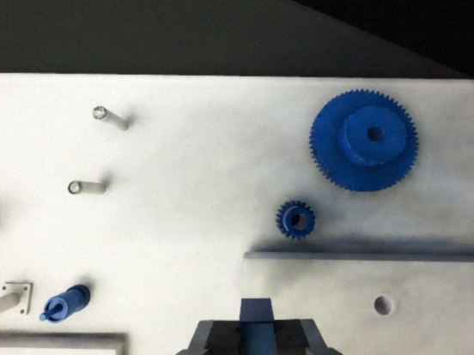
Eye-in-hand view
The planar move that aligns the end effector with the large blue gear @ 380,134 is 7 cm to the right and 9 cm up.
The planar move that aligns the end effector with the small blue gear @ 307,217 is 3 cm to the right and 4 cm up.
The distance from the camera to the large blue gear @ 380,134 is 12 cm.
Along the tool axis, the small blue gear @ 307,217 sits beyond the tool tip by 3 cm.
